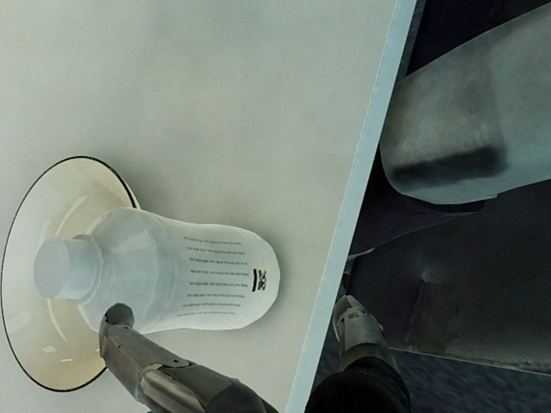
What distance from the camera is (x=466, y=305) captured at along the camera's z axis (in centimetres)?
48.3

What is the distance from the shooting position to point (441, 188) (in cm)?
34.8

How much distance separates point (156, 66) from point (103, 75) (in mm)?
70

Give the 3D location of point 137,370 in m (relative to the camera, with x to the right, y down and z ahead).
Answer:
(-0.042, 0.050, 0.155)

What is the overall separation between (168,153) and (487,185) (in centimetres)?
23.1

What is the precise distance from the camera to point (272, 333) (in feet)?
1.060

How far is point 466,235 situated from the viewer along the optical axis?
49.2cm

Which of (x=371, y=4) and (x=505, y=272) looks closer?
(x=371, y=4)

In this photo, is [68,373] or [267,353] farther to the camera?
[68,373]

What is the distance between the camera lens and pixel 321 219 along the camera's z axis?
31.5 centimetres

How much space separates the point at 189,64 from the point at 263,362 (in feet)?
0.760

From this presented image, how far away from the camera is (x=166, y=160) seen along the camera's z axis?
40.0cm

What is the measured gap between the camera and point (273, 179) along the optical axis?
339mm

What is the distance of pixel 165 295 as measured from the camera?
0.779 feet

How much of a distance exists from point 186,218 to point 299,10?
0.550 feet

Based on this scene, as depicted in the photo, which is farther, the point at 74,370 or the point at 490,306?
the point at 490,306

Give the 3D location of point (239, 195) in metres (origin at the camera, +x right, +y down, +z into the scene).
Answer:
(-0.025, -0.008, 0.354)
